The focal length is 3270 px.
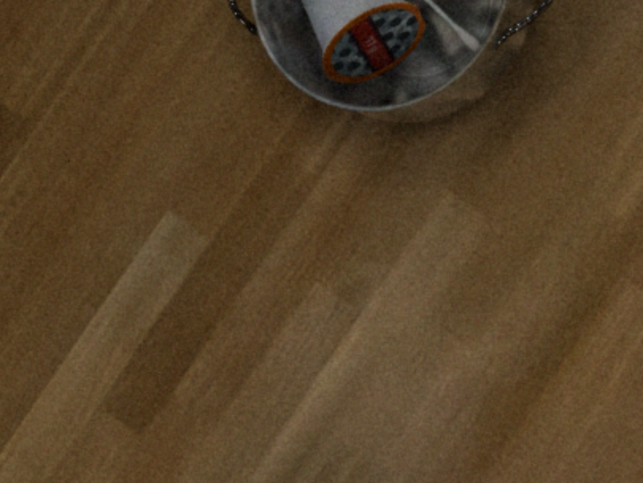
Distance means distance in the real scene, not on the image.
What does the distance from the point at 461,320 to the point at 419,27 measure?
13.1 centimetres

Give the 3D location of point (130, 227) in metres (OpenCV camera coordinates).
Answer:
(-0.088, -0.006, 1.508)

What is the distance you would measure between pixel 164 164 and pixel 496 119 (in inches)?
6.34

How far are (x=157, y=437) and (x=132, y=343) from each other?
0.149 ft

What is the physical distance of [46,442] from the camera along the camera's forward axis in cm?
150.6

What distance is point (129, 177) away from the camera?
1512 millimetres

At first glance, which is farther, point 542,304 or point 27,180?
point 27,180

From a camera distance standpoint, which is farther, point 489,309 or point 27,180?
point 27,180

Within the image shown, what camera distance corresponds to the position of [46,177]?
1.528 meters

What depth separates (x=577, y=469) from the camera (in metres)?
1.413

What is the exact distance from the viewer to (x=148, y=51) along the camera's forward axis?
1.519 m

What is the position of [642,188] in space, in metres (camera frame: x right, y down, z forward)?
(0.139, -0.023, 1.422)

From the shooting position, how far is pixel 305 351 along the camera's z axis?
146.7 centimetres

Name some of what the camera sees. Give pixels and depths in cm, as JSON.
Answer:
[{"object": "white coffee pod", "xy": [377, 19], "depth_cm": 143.4}, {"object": "cotton swab", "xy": [470, 45], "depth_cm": 145.4}]

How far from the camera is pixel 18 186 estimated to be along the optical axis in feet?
5.028

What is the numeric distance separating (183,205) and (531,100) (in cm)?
17.1

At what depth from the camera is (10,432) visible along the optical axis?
4.967ft
